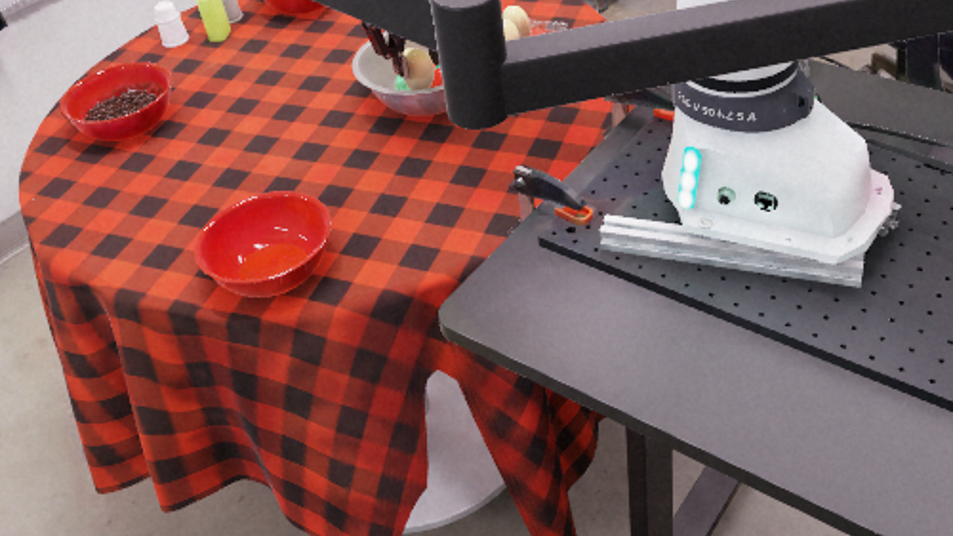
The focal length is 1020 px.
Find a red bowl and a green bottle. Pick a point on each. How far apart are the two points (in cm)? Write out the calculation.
Red bowl: at (124, 73), depth ≈ 157.6 cm
Green bottle: at (214, 14), depth ≈ 168.6 cm
Difference across the image ≈ 14.9 cm
Depth difference = 168.6 - 157.6 = 11.0 cm
Straight-line distance = sqrt(difference across the image^2 + depth difference^2) = sqrt(14.9^2 + 11.0^2) = 18.5 cm
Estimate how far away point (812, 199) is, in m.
0.935
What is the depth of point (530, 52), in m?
0.404
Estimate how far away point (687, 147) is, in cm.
96.2
